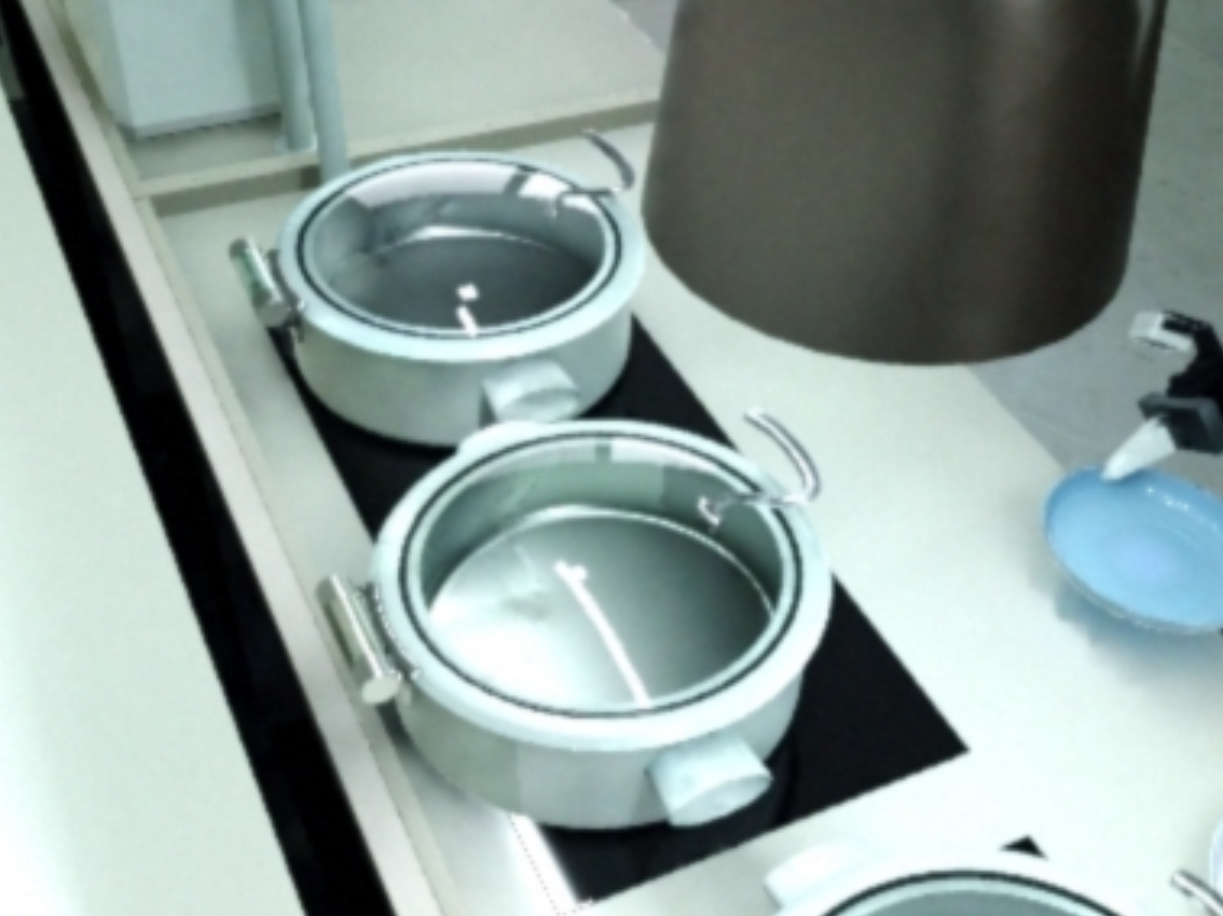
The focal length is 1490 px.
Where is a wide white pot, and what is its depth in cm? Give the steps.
Pixel: (496, 606)
Endpoints: (333, 637), (827, 611)
Size in pixels = √((827 − 333)² + (637 − 611)²) = 495 px
Actual size ≈ 34.8 cm
Distance from the camera = focal length × actual size / size in pixels = 1490 × 34.8 / 495 = 104.8 cm
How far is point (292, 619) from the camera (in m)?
1.176
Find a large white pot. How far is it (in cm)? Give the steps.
Pixel: (386, 283)
Endpoints: (260, 323), (643, 271)
Size in pixels = √((643 − 260)² + (323 − 271)²) = 387 px
Actual size ≈ 34.2 cm
Distance from the camera = focal length × actual size / size in pixels = 1490 × 34.2 / 387 = 131.7 cm
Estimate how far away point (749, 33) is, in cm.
43.7
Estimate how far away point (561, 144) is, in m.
1.753
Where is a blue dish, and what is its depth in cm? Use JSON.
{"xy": [1121, 529], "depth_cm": 128.1}
